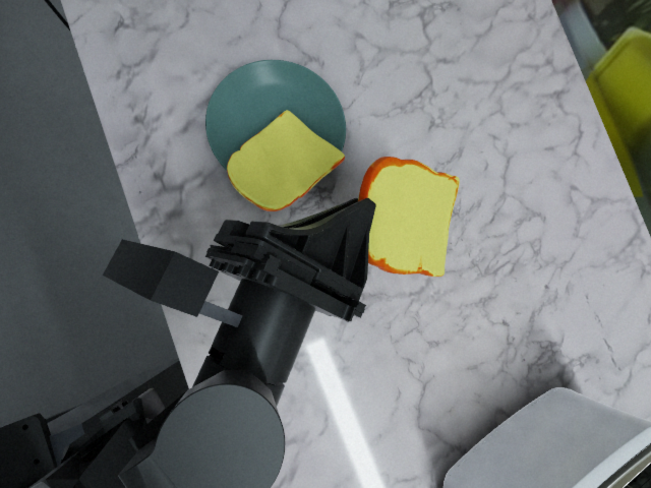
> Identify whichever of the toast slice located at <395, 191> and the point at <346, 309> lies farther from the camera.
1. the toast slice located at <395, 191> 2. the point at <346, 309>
1
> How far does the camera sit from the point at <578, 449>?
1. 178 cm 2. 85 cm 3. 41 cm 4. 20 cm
3
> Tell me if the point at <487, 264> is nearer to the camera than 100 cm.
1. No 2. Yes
2
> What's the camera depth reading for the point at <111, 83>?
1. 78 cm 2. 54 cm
2
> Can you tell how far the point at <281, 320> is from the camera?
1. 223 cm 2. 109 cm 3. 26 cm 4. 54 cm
3
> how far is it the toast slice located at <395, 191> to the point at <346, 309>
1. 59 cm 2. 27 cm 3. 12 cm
3
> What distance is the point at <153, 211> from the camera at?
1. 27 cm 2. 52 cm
2
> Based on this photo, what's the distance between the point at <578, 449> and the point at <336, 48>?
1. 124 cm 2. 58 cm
2
